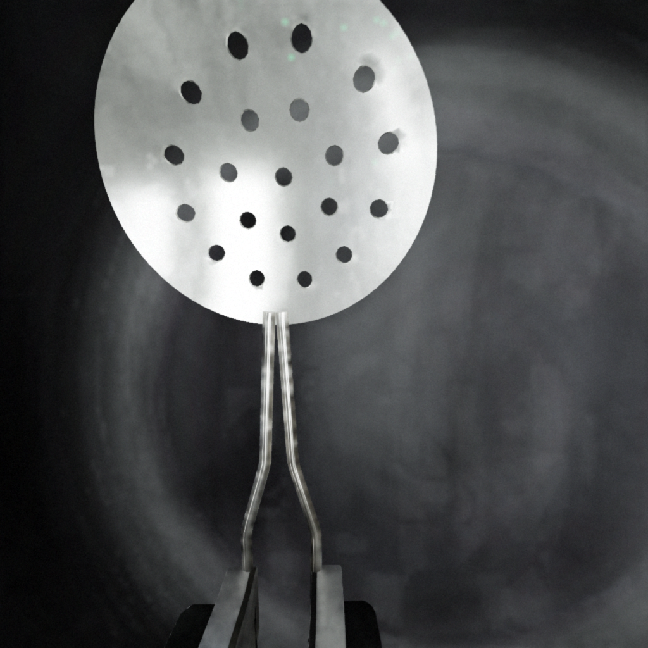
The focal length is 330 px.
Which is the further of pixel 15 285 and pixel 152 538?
pixel 152 538

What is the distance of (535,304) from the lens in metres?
0.099

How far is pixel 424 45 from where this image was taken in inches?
3.42

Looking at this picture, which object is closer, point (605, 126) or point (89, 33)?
point (89, 33)

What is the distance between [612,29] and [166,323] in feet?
0.482

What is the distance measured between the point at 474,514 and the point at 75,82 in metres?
0.163

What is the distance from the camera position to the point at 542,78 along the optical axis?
8.6 centimetres

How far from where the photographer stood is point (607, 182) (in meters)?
0.092

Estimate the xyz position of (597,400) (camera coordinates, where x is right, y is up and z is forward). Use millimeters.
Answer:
(84, -24, 100)

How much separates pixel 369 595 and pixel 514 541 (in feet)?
0.181

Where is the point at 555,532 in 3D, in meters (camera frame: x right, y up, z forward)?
(0.076, -0.069, 0.108)

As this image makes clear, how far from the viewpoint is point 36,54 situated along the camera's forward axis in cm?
6.4

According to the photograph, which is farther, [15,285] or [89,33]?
[15,285]

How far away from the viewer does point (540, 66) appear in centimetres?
8.5

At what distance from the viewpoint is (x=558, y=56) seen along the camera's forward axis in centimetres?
8.3

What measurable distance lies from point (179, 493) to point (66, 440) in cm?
4.3

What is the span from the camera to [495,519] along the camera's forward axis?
0.360ft
